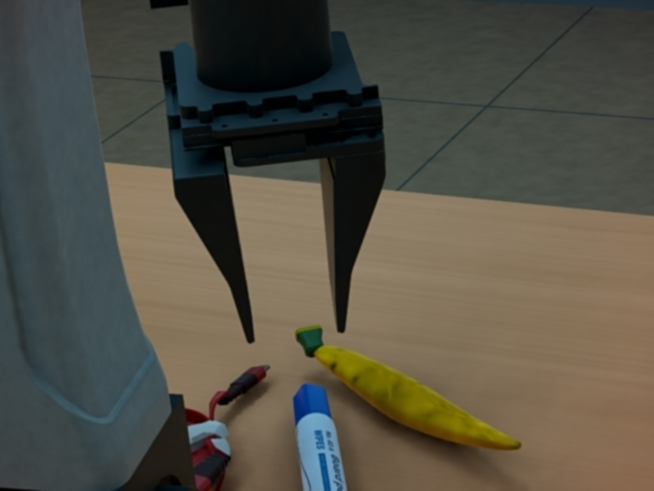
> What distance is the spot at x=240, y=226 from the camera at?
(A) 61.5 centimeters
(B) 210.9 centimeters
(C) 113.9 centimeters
(C) 113.9 centimeters
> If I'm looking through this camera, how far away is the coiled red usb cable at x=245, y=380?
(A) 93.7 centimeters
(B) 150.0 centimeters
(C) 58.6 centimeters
(A) 93.7 centimeters
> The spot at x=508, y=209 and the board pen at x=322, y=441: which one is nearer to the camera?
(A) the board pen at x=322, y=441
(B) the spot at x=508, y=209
(A) the board pen at x=322, y=441
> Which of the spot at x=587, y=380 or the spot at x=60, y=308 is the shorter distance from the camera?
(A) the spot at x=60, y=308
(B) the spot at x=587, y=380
(A) the spot at x=60, y=308
